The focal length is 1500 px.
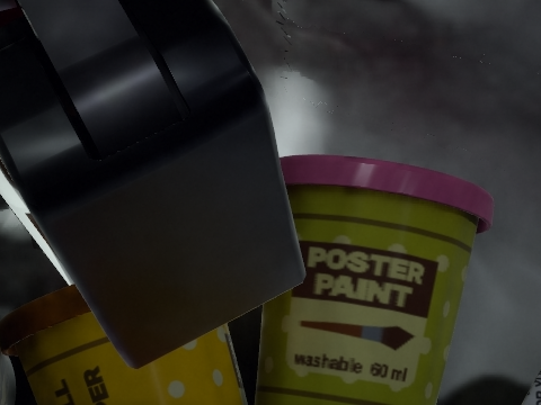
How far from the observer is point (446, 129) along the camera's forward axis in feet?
1.116

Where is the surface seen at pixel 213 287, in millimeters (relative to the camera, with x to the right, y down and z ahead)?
(-7, 11, 186)

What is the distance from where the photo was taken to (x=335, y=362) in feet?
0.986

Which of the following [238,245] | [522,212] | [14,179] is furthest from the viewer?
[522,212]

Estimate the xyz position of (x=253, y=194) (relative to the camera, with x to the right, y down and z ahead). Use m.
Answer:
(-0.002, -0.001, 0.170)

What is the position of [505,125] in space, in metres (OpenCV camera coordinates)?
(0.052, -0.017, 0.334)

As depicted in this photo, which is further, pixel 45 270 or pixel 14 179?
pixel 45 270

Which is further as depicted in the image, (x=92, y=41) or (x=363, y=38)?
(x=363, y=38)

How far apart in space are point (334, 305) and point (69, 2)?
0.503ft

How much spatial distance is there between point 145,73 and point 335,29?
0.173m

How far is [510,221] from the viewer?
1.126ft

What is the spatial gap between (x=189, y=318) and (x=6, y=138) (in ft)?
0.160

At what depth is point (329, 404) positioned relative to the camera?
300 millimetres

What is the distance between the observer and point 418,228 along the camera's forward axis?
30.4cm

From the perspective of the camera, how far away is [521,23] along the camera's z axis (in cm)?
30.6

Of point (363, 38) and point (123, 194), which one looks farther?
point (363, 38)

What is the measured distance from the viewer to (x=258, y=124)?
156 mm

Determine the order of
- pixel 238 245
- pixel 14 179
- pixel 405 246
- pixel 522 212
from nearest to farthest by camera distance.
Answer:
pixel 14 179 < pixel 238 245 < pixel 405 246 < pixel 522 212

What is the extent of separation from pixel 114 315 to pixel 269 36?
167mm

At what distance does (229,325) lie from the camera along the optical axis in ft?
1.127

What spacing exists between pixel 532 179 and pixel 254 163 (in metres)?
0.185

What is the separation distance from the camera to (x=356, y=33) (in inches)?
12.61

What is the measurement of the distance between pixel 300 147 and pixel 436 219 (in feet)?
0.183
